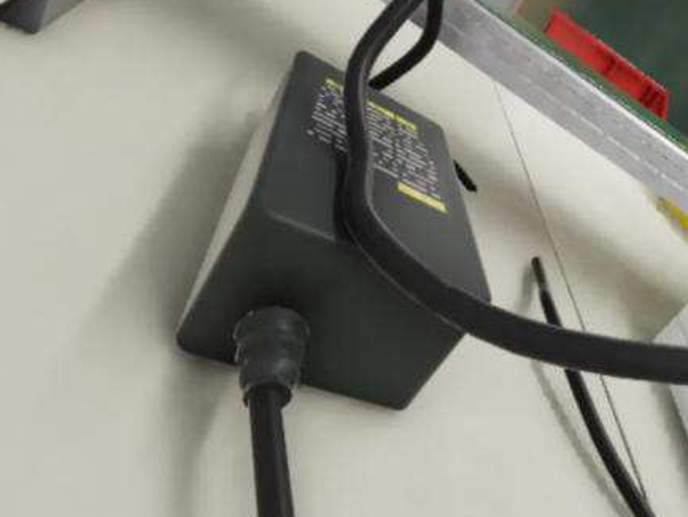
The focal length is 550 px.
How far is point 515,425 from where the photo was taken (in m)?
0.120

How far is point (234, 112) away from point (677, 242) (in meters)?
0.307

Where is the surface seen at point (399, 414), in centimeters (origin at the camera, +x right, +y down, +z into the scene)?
(1.3, 2.9, 10.8)

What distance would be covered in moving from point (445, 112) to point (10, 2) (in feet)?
0.629

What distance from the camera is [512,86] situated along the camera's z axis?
16.2cm

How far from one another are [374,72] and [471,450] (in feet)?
0.695

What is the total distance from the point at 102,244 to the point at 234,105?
7.7cm

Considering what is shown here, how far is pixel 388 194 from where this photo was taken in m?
0.104

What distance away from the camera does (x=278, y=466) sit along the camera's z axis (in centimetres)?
7.0

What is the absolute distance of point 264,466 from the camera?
0.070 metres

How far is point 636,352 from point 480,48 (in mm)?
128

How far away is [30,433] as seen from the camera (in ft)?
0.268

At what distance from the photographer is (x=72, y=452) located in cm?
8.2

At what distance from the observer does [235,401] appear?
0.316 ft

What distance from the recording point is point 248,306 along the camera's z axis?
0.092 meters

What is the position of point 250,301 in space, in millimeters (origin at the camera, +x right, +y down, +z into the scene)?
(-12, 6, 92)

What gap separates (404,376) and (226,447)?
3.0 centimetres

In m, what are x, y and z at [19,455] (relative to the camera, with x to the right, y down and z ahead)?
(-0.035, 0.022, 0.079)
